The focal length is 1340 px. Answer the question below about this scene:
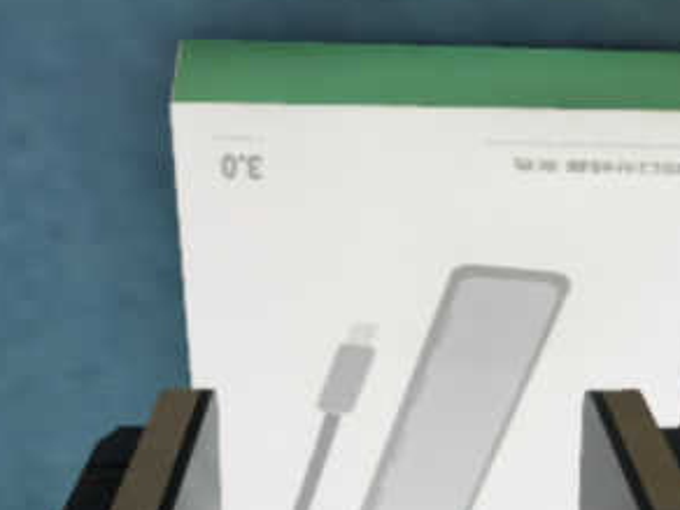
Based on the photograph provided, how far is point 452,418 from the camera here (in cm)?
30.2

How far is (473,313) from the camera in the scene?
0.930 ft

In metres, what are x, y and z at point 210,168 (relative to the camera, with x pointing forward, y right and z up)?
(0.264, -0.025, 0.017)

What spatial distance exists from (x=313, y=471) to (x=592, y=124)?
0.11m

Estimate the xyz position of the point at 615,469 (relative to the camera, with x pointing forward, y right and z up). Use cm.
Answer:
(15.3, 3.1, -2.4)

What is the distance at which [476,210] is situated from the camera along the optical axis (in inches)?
10.53

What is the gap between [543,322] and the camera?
0.28 m

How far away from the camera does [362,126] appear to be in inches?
10.10

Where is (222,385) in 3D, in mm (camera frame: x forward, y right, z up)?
(298, -26, -29)

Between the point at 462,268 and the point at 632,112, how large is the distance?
0.05m

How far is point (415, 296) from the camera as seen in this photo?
0.923ft

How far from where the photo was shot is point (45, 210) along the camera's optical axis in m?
0.30

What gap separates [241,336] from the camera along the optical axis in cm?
28.9

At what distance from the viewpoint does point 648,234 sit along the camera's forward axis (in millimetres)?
270
